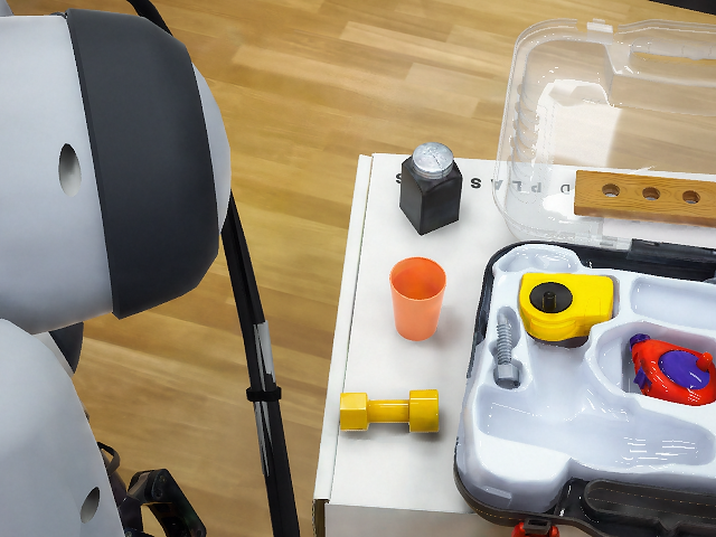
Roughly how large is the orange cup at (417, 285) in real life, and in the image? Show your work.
True size ≈ 6.2 cm
Edges: (417, 256), (417, 341)
Apparent size = 341 - 256 = 85 px
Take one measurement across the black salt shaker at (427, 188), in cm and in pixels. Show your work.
True size ≈ 4.7 cm
Edges: (400, 187), (461, 190)
Apparent size = √((461 - 400)² + (190 - 187)²) = 61 px
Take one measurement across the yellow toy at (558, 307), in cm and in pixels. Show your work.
True size ≈ 6.5 cm
Edges: (519, 307), (612, 307)
Apparent size = 612 - 519 = 93 px
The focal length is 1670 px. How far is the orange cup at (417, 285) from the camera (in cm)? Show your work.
Depth = focal length × true size / apparent size = 1670 × 6.2 / 85 = 121.8 cm
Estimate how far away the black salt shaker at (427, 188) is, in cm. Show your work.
Depth = focal length × true size / apparent size = 1670 × 4.7 / 61 = 128.7 cm
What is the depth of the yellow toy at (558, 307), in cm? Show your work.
Depth = focal length × true size / apparent size = 1670 × 6.5 / 93 = 116.7 cm
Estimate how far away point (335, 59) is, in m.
1.55
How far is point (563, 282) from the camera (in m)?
1.17
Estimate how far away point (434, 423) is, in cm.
113.0
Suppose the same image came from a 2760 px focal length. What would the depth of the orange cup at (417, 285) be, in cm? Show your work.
Depth = focal length × true size / apparent size = 2760 × 6.2 / 85 = 201.3 cm
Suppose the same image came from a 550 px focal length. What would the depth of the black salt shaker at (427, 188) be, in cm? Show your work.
Depth = focal length × true size / apparent size = 550 × 4.7 / 61 = 42.4 cm
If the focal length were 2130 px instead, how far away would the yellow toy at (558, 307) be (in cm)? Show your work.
Depth = focal length × true size / apparent size = 2130 × 6.5 / 93 = 148.9 cm
